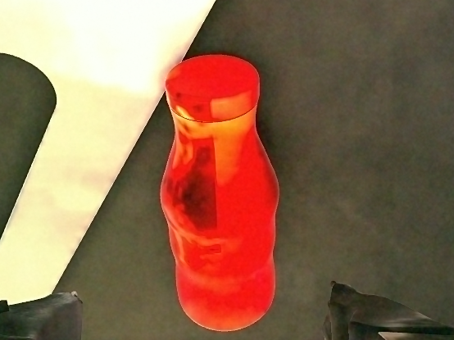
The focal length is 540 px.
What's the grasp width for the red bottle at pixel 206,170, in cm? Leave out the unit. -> 2.7
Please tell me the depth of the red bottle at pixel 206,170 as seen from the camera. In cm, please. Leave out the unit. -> 12.1
